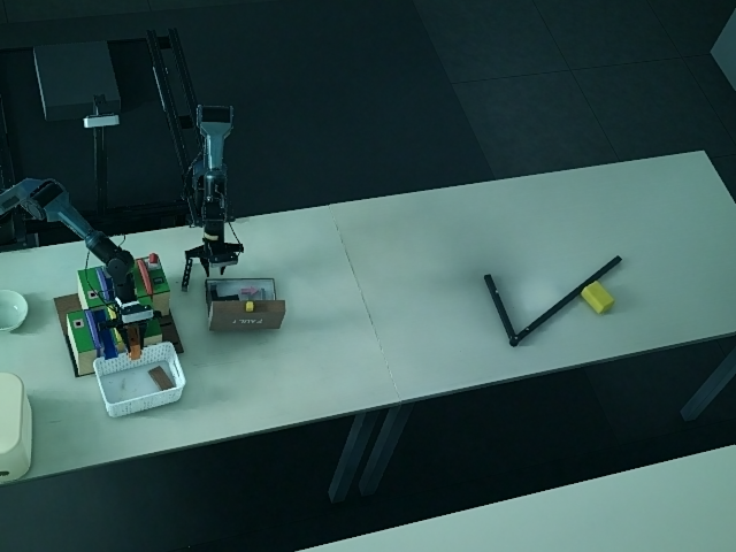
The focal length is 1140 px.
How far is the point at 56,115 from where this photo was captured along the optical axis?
3.541m

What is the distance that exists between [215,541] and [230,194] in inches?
55.73

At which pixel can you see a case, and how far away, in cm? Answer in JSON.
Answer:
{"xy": [273, 314], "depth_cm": 313.7}

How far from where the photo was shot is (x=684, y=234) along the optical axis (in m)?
3.747

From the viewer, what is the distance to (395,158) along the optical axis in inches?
185.68

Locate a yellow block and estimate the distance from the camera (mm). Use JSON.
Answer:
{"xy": [602, 296], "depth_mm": 3488}

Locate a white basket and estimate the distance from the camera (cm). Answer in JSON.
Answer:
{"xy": [124, 395], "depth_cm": 305.7}

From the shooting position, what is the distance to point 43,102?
11.682 ft

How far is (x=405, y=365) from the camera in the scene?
326.9cm

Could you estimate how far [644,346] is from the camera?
3.458 meters

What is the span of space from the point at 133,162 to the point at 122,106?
0.769 ft

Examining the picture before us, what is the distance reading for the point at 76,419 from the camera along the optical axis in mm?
2997

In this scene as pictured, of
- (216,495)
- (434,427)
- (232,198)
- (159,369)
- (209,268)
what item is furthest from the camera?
(232,198)

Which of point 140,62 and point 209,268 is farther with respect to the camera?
point 140,62

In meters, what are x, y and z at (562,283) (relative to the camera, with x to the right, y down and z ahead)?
(0.606, 0.023, 3.540)

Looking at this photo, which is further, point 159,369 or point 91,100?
point 91,100

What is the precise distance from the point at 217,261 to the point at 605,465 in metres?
1.744

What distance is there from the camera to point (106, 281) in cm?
309.9

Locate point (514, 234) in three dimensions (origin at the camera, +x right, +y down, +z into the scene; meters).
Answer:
(0.466, -0.133, 3.617)

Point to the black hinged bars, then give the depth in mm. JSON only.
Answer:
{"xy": [523, 334], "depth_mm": 3384}

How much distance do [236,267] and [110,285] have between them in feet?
1.326
